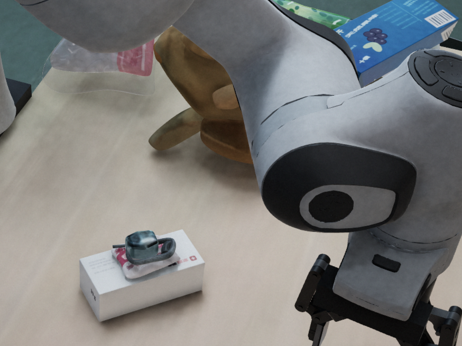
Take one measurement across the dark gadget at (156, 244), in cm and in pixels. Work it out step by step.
Physical size ≈ 5.6 cm
Opposite edges: (125, 250), (174, 241)
Size in the image = sqrt((174 - 125)^2 + (250 - 241)^2) = 50 px
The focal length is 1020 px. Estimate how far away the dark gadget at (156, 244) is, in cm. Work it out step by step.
Distance = focal length * physical size / size in the image = 1020 * 5.6 / 50 = 114.2 cm
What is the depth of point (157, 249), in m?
1.114
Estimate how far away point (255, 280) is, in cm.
118.8
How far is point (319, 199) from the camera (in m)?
0.728
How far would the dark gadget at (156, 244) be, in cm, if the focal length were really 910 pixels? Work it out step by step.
Distance = focal length * physical size / size in the image = 910 * 5.6 / 50 = 101.9 cm
